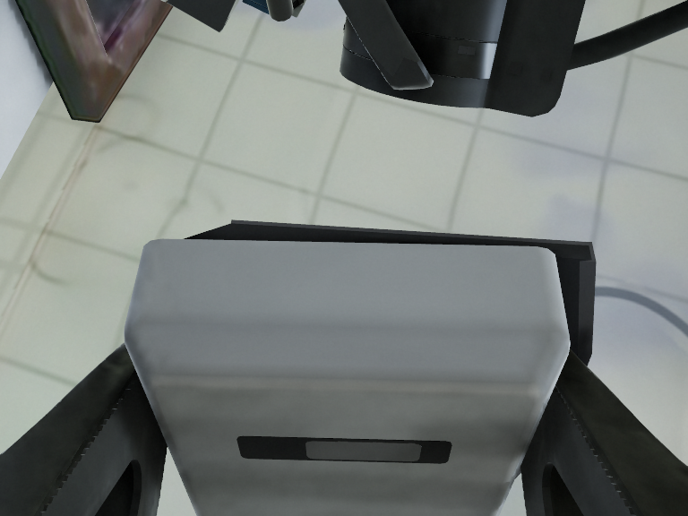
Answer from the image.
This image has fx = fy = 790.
- Which one's further back, point (x=10, y=285) or the grey chalkboard eraser at (x=310, y=410)?
- Point (x=10, y=285)
- which is nearer, point (x=427, y=376) or point (x=477, y=5)
- Point (x=427, y=376)
- Say which is nearer to the lens: point (x=589, y=356) or point (x=305, y=118).
- Point (x=589, y=356)
- I'd like the distance from the camera to point (x=453, y=68). Roughly is fine. Don't use digits.
- Twenty-three centimetres
